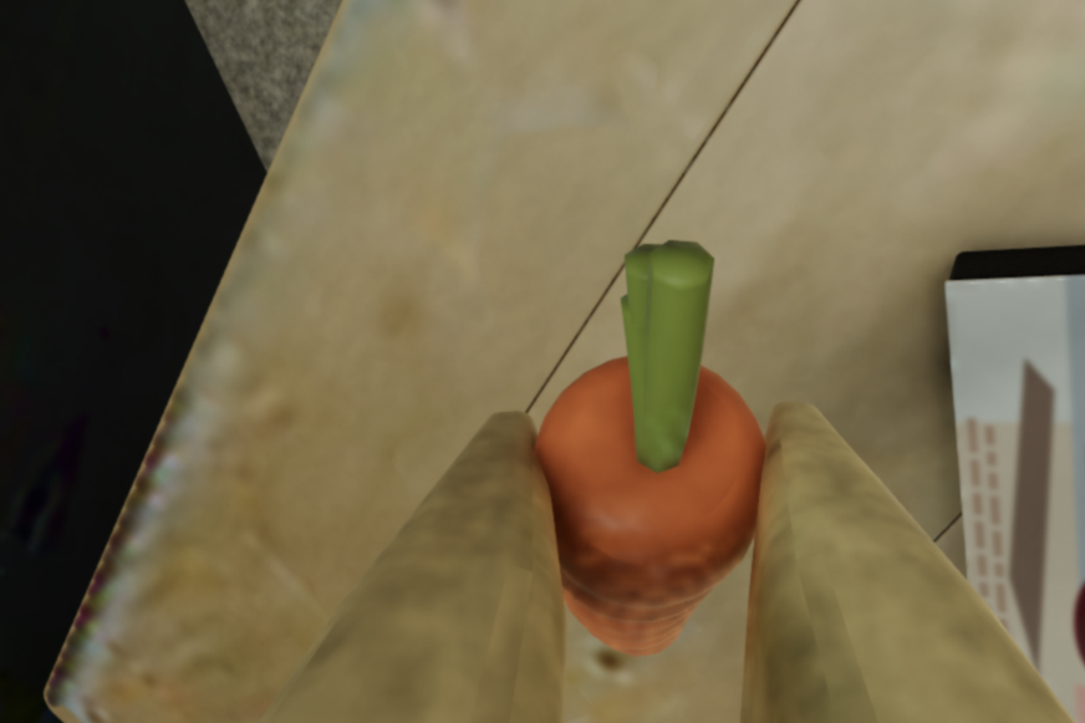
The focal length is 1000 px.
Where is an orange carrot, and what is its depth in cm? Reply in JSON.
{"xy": [670, 433], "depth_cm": 11.9}
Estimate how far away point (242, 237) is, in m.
0.439
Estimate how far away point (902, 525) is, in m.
0.111
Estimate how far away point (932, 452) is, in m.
0.351
